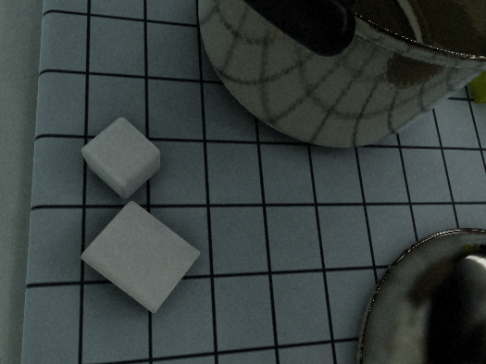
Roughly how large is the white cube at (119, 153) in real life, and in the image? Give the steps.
Physical span ≈ 3.8 cm
Opposite edges: (99, 133), (146, 180)
Span in the image = √((146 − 99)² + (180 − 133)²) = 66 px
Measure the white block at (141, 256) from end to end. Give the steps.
Physical span ≈ 5.0 cm
Opposite edges: (104, 227), (177, 283)
Span in the image = √((177 − 104)² + (283 − 227)²) = 92 px
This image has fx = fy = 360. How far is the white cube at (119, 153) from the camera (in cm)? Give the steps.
Depth = focal length × physical span / span in the image = 360 × 3.8 / 66 = 20.7 cm
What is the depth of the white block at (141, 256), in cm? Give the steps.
Depth = focal length × physical span / span in the image = 360 × 5.0 / 92 = 19.6 cm
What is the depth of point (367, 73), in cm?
17.7
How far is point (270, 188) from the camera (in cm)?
24.9
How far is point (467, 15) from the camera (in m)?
0.267
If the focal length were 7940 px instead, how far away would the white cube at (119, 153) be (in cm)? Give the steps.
Depth = focal length × physical span / span in the image = 7940 × 3.8 / 66 = 457.2 cm
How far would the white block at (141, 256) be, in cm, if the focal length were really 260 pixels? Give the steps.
Depth = focal length × physical span / span in the image = 260 × 5.0 / 92 = 14.1 cm
